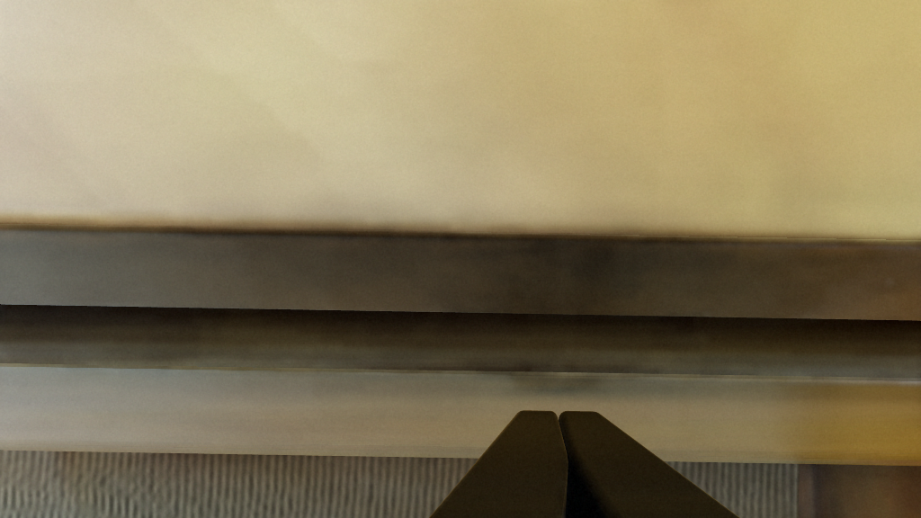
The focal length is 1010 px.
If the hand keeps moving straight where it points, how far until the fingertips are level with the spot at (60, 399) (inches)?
0.8 inches
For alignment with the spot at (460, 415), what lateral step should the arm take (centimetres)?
left by 1.1 centimetres
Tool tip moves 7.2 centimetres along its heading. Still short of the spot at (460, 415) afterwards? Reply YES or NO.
NO
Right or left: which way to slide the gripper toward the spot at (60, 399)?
left
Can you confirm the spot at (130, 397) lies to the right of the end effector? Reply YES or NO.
NO
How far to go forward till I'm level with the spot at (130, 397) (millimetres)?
15 millimetres
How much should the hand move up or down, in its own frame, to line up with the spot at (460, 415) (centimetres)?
down by 1.4 centimetres
